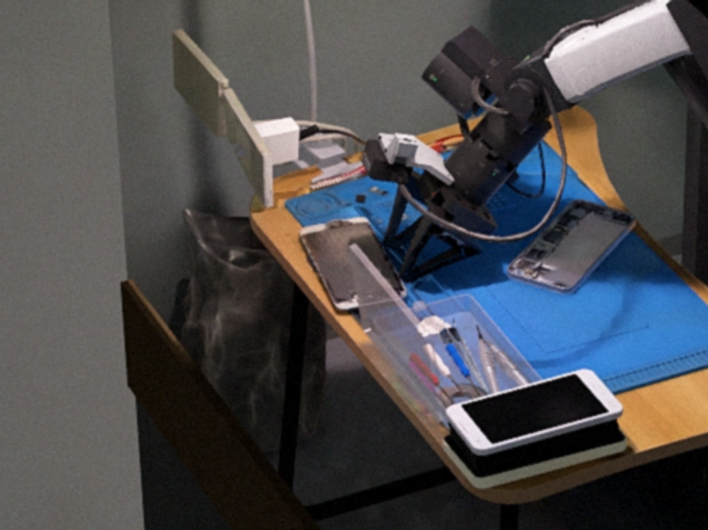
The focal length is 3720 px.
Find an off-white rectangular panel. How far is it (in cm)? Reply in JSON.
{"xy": [209, 91], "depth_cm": 371.9}
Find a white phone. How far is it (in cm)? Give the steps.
Position in the image: (578, 389)
Edge pixels: (458, 433), (610, 391)
Size in the image = sqrt((610 - 458)^2 + (433 - 391)^2) = 158 px
Actual size: about 15.2 cm
Depth = focal length * actual size / size in the image = 3720 * 15.2 / 158 = 357.9 cm
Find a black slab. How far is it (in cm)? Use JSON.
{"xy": [578, 443], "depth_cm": 338.3}
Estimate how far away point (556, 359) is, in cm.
352.2
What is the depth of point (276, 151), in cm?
366.8
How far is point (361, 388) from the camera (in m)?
4.236
